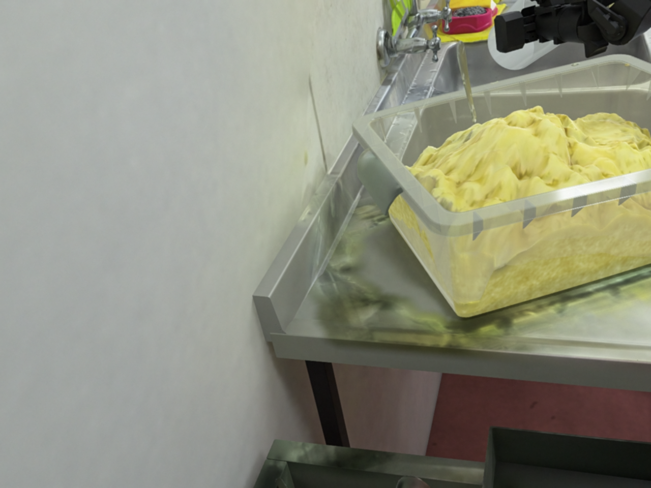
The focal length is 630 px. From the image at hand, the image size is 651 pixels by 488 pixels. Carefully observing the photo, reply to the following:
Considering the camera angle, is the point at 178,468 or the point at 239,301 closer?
the point at 178,468

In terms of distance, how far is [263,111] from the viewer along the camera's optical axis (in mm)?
710

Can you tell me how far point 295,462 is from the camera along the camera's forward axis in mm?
689

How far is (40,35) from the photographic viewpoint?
0.401 m

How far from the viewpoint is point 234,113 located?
2.120 ft

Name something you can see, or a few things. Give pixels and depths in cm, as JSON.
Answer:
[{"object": "chrome double tap", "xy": [386, 51], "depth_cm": 115.7}]

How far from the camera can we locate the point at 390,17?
1235 mm

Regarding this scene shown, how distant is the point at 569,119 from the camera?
775 millimetres

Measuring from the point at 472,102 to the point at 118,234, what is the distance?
51.0 cm

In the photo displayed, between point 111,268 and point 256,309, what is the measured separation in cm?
25.6

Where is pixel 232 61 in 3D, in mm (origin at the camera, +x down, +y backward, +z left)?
(-184, -640, 94)

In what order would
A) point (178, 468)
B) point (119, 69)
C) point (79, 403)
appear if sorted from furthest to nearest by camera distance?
point (178, 468)
point (119, 69)
point (79, 403)

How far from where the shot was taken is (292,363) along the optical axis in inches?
32.00

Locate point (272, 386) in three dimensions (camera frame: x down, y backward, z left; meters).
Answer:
(0.170, -0.756, 0.063)

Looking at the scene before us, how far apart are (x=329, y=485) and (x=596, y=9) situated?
766 millimetres

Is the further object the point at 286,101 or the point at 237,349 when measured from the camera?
the point at 286,101

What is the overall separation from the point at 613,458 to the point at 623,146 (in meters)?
0.351

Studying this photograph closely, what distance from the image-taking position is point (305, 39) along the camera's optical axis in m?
0.824
